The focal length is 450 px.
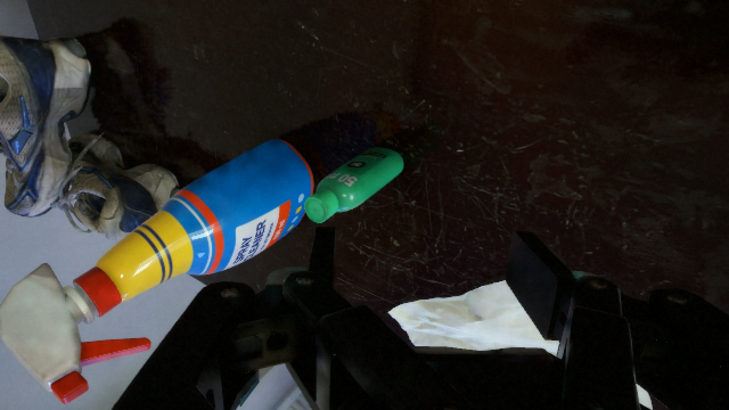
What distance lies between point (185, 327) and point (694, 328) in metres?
0.12

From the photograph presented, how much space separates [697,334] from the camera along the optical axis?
0.11m

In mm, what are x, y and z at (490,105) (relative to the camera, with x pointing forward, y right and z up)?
(322, 90, 72)

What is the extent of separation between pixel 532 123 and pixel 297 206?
0.23 meters

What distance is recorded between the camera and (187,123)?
537mm

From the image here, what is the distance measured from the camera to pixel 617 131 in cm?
28.4

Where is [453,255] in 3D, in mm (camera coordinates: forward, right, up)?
(399, 80, -45)

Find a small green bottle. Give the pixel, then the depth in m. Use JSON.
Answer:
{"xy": [350, 183], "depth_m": 0.336}

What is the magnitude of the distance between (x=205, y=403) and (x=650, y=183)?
0.30m

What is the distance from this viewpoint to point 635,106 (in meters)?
0.27

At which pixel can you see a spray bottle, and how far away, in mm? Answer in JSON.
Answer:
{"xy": [267, 181], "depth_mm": 400}

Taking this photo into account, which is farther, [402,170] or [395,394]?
[402,170]

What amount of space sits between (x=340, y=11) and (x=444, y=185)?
0.16 metres

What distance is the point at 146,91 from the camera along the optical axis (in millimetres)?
557

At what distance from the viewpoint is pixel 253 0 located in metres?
0.40

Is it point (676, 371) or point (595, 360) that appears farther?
point (676, 371)

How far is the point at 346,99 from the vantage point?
39.1 centimetres

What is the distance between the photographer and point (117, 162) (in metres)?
0.64

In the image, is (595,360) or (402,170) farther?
(402,170)
